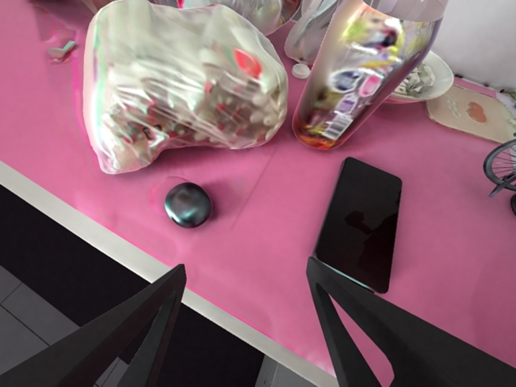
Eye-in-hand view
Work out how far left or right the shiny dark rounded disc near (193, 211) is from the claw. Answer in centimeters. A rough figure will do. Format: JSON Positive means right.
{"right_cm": -6}

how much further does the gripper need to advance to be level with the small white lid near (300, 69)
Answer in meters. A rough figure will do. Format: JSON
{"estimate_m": 0.30}

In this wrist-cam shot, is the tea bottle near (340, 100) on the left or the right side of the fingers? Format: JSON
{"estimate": "right"}

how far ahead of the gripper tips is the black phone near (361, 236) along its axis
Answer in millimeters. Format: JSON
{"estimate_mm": 66}

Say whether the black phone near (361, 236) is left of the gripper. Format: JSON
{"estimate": false}

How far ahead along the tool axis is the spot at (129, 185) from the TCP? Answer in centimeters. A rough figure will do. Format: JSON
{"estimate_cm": 13}

